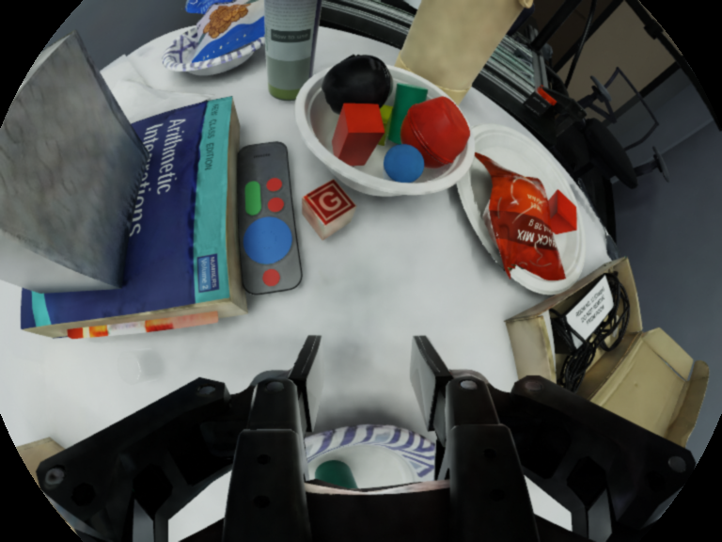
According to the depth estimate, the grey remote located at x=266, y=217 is 20 centimeters from the camera.
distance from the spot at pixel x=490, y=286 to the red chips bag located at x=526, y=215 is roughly 8 centimeters
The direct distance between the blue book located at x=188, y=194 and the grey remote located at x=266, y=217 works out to 7 centimeters.
